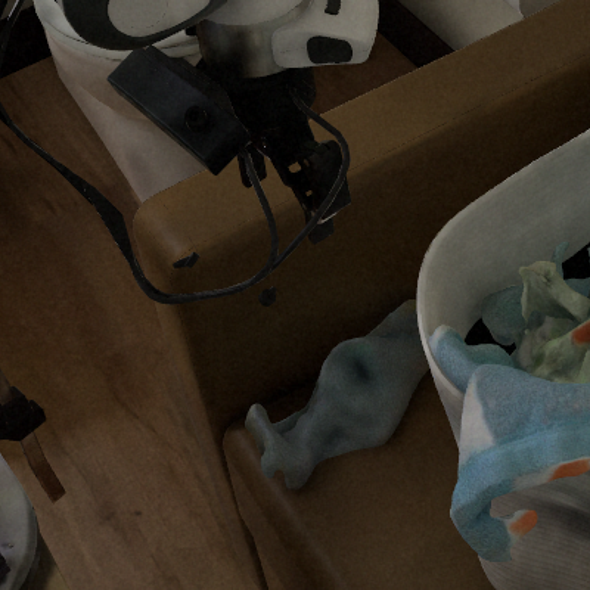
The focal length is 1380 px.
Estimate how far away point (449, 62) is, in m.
1.373
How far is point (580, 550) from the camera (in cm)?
107.8
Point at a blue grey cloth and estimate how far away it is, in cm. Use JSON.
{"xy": [354, 378], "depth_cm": 137.1}
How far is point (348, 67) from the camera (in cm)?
252.5
